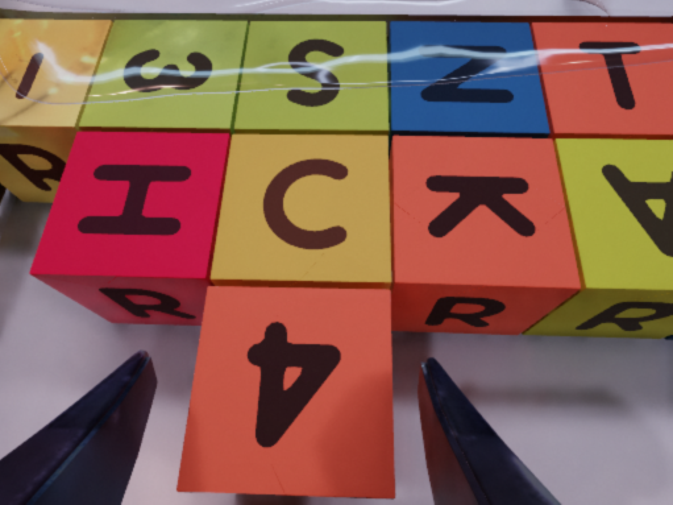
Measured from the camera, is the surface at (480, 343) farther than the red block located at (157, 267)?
Yes.
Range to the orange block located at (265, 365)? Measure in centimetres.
Around 11.4cm.
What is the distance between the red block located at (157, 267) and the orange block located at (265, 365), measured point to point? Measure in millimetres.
Around 41mm.
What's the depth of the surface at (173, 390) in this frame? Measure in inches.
Around 6.3in.
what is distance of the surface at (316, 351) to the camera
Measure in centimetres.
Around 11.5cm.
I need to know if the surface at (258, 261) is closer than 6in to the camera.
Yes.
